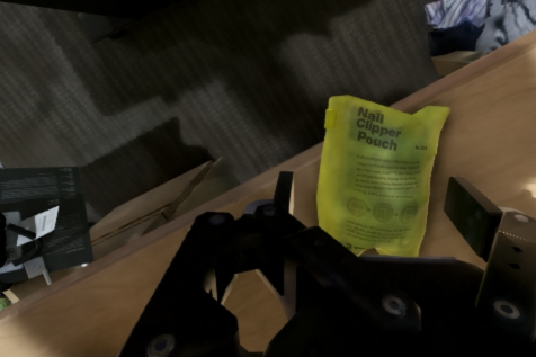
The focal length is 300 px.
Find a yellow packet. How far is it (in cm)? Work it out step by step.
Location: (351, 210)
Endpoints: (371, 248), (388, 107)
Size in pixels = sqrt((388 - 371)^2 + (248 - 107)^2) = 142 px
Real size: about 7.8 cm
Depth = focal length * real size / size in pixels = 300 * 7.8 / 142 = 16.5 cm
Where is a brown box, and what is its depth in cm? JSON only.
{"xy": [167, 197], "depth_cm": 73.7}
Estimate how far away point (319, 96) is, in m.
0.923
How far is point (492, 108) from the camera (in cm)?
15.7
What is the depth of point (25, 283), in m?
0.395
